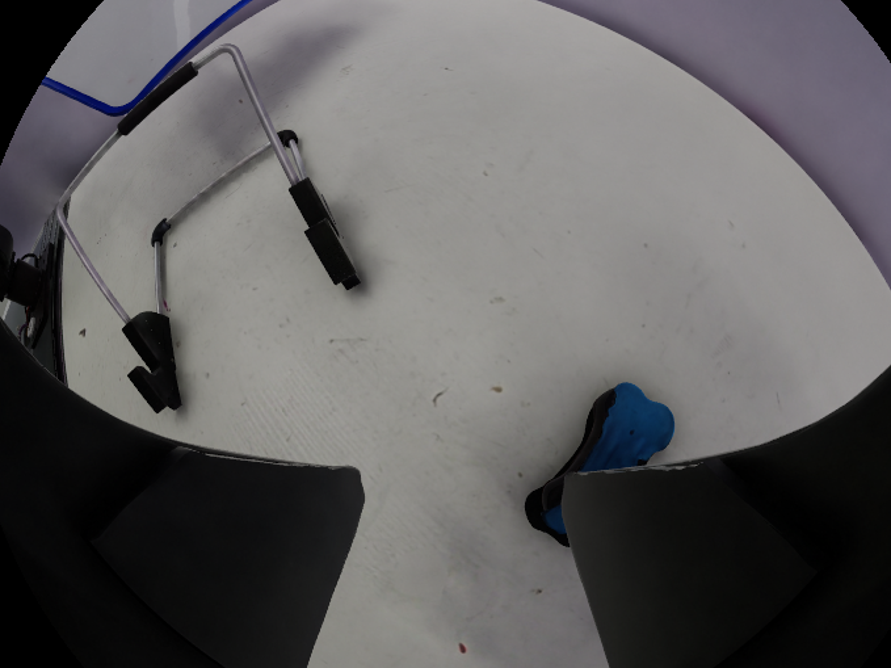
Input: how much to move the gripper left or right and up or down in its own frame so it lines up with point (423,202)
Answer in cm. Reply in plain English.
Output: Shift 2.7cm to the left and 7.1cm up.
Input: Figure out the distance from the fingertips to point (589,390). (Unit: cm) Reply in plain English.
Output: About 10.1cm from point (589,390).
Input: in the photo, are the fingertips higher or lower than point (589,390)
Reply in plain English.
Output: The fingertips are lower in the photo.
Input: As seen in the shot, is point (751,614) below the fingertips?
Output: Yes.
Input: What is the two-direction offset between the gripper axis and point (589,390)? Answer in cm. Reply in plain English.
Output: You'd move 6.1cm to the right and 1.9cm down.
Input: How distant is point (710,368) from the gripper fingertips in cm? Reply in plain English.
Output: Distance is 15.8cm.
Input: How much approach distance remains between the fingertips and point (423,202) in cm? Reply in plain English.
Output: 14.5cm.
